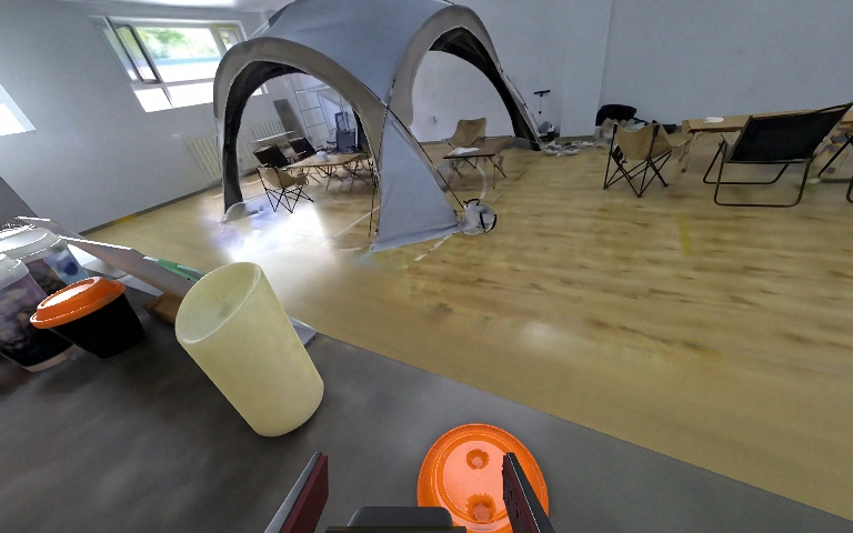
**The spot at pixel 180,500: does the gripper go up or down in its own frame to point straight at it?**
down

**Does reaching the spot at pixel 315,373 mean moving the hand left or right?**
left

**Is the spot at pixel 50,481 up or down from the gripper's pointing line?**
down

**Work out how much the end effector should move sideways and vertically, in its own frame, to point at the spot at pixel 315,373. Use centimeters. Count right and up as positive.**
-10.4, -1.2

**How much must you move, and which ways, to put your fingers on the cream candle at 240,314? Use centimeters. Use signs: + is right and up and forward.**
-12.7, 6.4, 7.1

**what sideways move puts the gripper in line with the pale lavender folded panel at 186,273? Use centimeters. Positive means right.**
-21.8

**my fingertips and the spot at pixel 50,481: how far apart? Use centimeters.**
37.4

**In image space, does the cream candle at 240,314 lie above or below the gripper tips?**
above

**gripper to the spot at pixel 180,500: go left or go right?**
left

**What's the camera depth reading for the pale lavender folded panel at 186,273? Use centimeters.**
27.9

